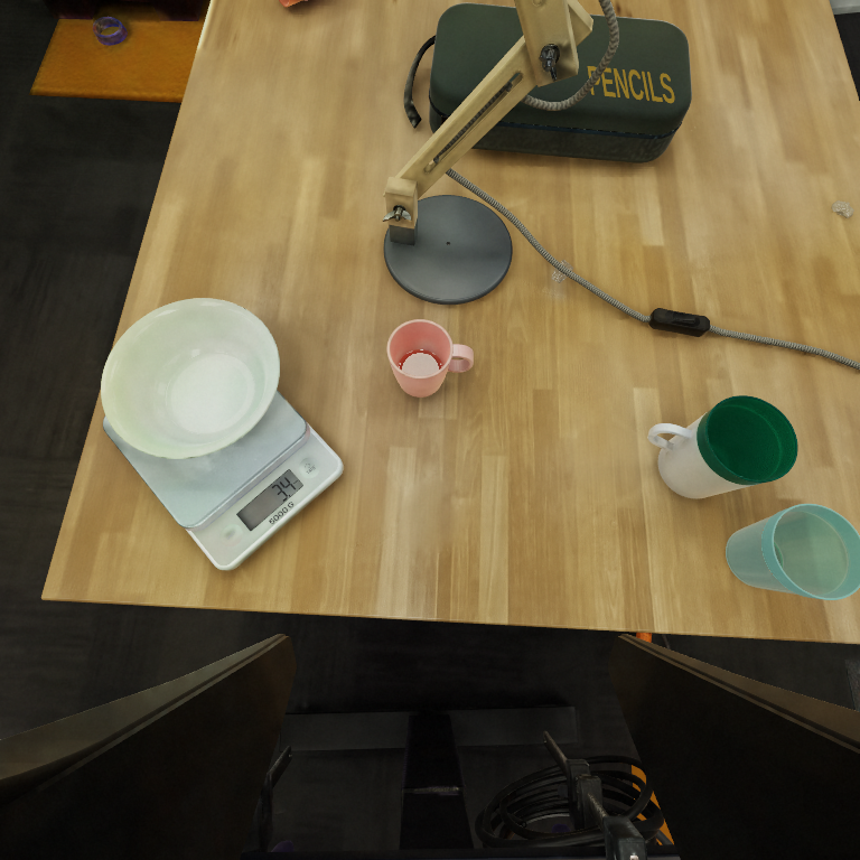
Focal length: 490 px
- Along the gripper's pointing direction, how far is the fingertip plane from the white bowl at pixel x=202, y=404?
- 35.6 cm
- Please report the distance between the fingertips and the pink cup at pixel x=411, y=352.
- 42.6 cm
- how far left-right is the white bowl at pixel x=202, y=404 relative to the hand
- 22.7 cm left
- Required end-effector translation to point x=620, y=834?
- 11.6 cm right, then 27.7 cm down, then 7.0 cm forward
- left or right of the jaws: point x=334, y=501
- left
